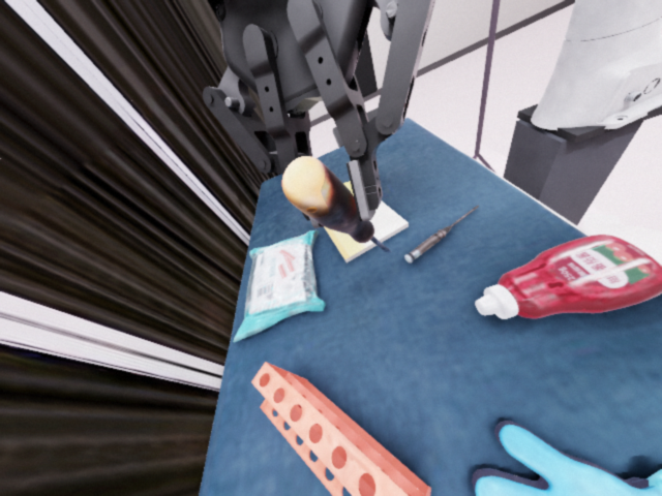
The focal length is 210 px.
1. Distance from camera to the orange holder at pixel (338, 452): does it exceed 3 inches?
Yes.
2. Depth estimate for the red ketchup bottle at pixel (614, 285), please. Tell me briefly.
It's 8.8 inches away.
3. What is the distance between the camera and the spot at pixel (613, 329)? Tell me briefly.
Estimated at 9.2 inches.
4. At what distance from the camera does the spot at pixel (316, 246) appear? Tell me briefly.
Maybe 19.4 inches.
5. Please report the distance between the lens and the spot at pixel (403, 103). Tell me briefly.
It's roughly 3.9 inches from the lens.
